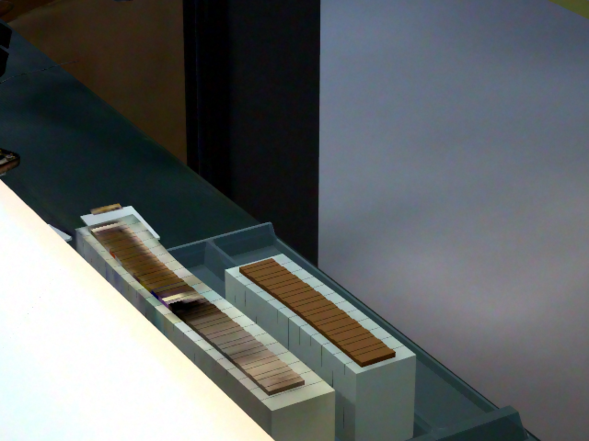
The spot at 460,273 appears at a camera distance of 9.4 ft.
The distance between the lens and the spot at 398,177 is 10.4 ft.
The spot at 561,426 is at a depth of 8.1 ft.
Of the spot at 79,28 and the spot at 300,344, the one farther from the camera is the spot at 79,28.
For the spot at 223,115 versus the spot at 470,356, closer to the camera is the spot at 223,115.
